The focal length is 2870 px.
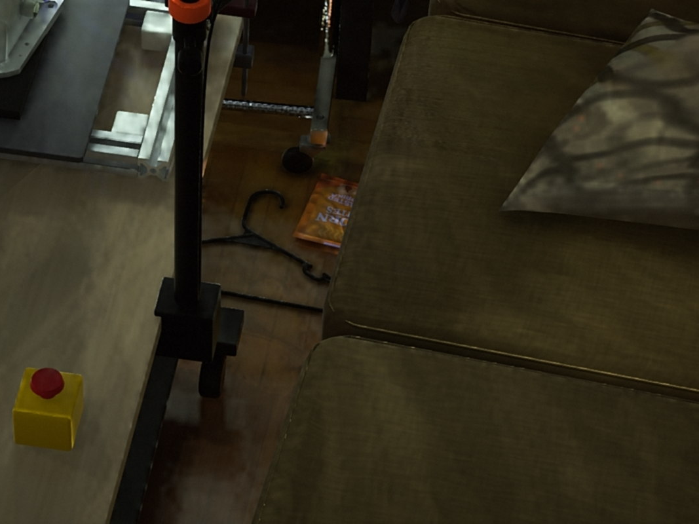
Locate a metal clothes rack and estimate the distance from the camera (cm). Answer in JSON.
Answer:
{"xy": [329, 30], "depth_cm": 453.1}

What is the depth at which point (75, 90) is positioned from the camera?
138.91 inches

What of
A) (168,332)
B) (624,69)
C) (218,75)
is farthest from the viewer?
(624,69)

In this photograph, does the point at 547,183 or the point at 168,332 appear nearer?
the point at 168,332

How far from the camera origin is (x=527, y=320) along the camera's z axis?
12.215 ft

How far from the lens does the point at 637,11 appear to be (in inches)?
163.95

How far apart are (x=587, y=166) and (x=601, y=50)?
38.6 centimetres

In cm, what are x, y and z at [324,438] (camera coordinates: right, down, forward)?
(-3.1, 22.0, 357.6)

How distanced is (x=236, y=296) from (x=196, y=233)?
43.15 inches

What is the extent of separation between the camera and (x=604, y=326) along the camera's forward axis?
12.208 feet

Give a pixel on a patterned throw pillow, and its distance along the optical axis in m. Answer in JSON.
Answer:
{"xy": [639, 163], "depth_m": 3.738}

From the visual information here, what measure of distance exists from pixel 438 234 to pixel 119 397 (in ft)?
2.33

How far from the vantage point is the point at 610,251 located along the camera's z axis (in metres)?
3.81

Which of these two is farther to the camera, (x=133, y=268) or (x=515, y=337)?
(x=515, y=337)

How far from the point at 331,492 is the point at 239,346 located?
2.627 feet

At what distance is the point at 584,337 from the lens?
370.9 cm

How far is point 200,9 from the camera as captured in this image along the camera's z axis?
3006 millimetres

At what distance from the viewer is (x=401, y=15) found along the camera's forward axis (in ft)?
14.32

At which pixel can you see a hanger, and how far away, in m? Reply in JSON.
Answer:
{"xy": [255, 240], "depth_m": 4.432}

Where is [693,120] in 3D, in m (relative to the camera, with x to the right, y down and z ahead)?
(0.457, -0.188, 3.817)
